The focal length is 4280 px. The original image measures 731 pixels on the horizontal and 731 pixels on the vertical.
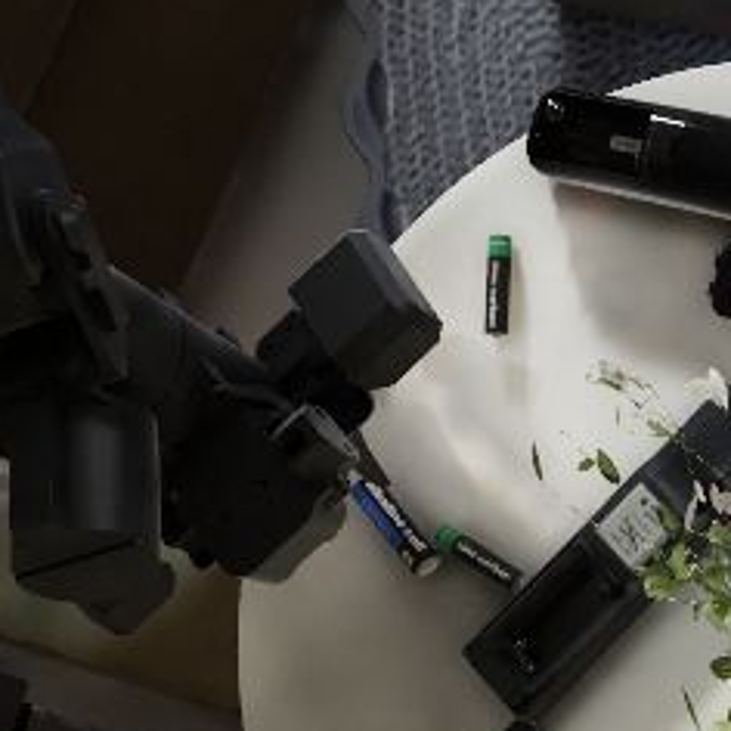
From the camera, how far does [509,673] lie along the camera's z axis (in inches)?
69.40

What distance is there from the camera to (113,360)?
1.588 m

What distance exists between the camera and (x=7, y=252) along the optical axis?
1567mm

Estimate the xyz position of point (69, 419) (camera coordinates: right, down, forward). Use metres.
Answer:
(-0.111, 0.020, 1.604)

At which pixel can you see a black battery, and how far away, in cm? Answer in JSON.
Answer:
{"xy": [382, 512], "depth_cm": 181.7}

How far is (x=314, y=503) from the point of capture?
1649 mm

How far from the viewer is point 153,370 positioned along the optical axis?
164.7 cm

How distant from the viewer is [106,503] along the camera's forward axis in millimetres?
1588

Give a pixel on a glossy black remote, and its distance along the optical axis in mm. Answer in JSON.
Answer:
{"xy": [686, 168], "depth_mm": 1764}

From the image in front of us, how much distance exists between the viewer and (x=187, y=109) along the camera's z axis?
8.222 feet

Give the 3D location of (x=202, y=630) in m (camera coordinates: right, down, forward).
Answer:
(-0.079, 0.129, 2.079)

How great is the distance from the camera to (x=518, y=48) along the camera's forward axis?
2.522 meters

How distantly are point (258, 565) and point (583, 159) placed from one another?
262 millimetres
